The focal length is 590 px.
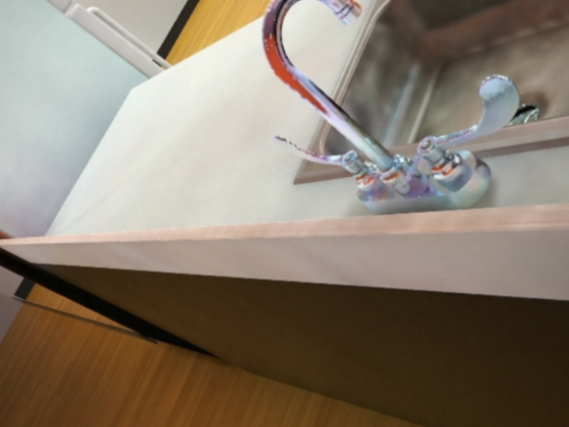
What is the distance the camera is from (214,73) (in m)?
1.327

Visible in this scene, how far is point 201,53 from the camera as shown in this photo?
1491mm

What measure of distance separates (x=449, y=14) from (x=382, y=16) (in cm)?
9.8

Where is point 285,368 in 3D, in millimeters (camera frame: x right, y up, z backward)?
(3, -402, -1536)

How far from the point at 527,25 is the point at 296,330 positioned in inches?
22.54

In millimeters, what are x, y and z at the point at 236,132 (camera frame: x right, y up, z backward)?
(-86, 145, -1053)

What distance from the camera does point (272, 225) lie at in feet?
1.920

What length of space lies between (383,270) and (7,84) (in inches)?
59.27

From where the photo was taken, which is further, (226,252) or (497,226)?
(226,252)

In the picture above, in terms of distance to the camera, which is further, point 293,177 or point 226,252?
point 293,177

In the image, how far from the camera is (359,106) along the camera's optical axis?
2.797 ft

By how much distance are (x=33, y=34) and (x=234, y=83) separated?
2.852ft

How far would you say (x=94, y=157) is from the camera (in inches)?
69.10

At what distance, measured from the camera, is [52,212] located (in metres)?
1.736

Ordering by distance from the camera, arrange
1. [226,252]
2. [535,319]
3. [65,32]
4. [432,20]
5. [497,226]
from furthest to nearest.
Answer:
[65,32] → [432,20] → [226,252] → [535,319] → [497,226]

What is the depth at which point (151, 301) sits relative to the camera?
1384mm

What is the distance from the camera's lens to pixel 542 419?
2.754 ft
